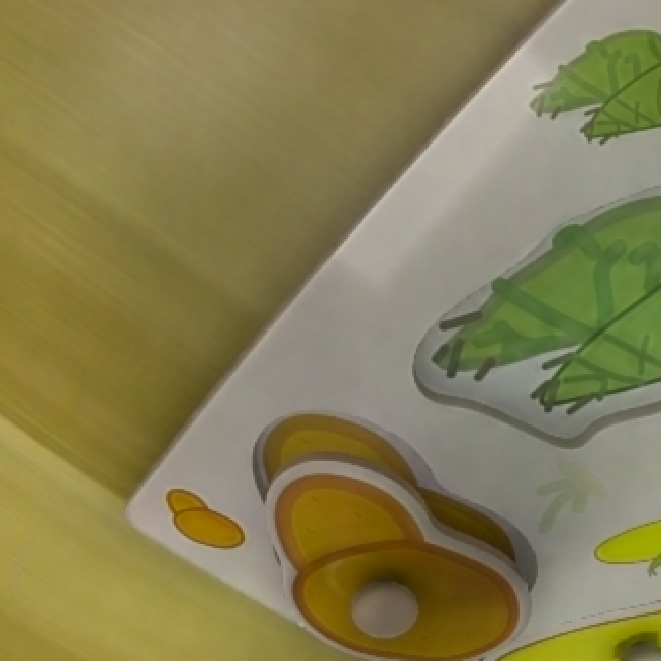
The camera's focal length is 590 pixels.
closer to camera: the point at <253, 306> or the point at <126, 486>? point at <253, 306>
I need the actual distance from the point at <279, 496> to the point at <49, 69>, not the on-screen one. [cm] 9.0
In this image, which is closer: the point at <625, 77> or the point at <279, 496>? point at <625, 77>
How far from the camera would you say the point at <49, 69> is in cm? 9.0
